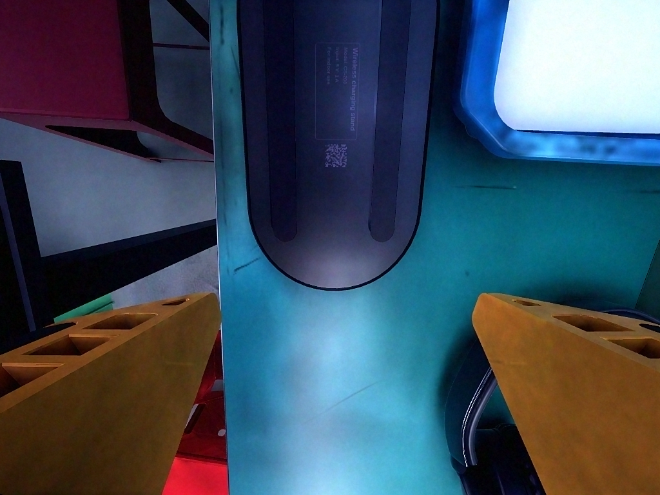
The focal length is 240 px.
The distance between the lens and the blue tray at (502, 142) is 0.12 m.
Between the spot at (464, 280) and the spot at (193, 106), the greater distance from the camera belongs to the spot at (193, 106).
Seen from the camera, the black strip at (283, 203) lies at a depth of 0.12 m.
